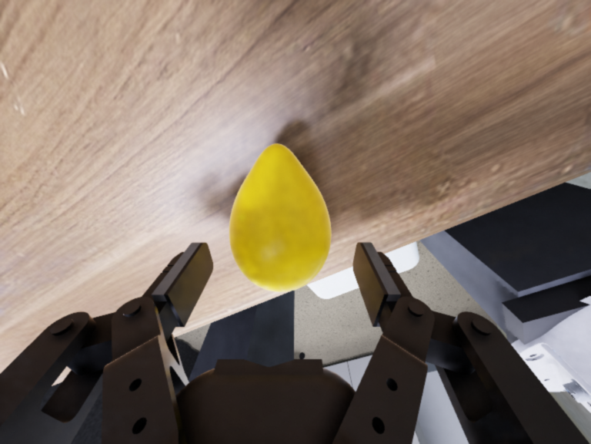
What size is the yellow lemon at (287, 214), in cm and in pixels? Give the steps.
True size ≈ 6.3 cm
Edges: (253, 283), (308, 173)
Size in pixels = √((308 − 253)² + (283 − 173)²) = 123 px
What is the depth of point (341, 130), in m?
0.114
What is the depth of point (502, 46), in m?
0.094
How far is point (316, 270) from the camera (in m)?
0.102
